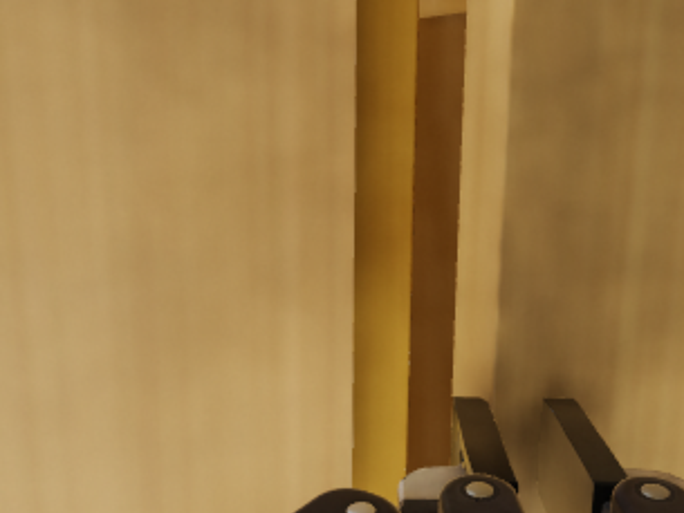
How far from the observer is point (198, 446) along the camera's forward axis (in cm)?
17.6

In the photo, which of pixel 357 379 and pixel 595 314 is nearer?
pixel 595 314

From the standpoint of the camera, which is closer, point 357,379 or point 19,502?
point 19,502

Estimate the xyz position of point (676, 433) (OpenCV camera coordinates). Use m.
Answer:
(0.077, 0.041, 0.181)

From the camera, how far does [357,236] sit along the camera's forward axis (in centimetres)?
20.0

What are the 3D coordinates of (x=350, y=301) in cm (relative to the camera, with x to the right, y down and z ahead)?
(0.2, 1.0, 18.2)

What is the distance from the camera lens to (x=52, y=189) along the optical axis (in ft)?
0.51

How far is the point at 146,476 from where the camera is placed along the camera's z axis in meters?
0.17

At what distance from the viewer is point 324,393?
0.18m

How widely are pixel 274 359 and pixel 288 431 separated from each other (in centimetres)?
1.8

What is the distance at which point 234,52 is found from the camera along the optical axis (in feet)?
0.53

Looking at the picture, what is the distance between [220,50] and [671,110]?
9.2 centimetres

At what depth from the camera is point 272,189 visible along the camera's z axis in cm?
17.0

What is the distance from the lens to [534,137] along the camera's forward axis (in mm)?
151

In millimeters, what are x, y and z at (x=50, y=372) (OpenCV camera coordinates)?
(-58, 23, 161)

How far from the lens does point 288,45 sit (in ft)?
0.54

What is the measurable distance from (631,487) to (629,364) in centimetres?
5.5

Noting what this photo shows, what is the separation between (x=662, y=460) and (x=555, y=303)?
0.171 feet

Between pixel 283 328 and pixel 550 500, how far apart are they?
0.07 meters

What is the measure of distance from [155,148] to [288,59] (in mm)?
33
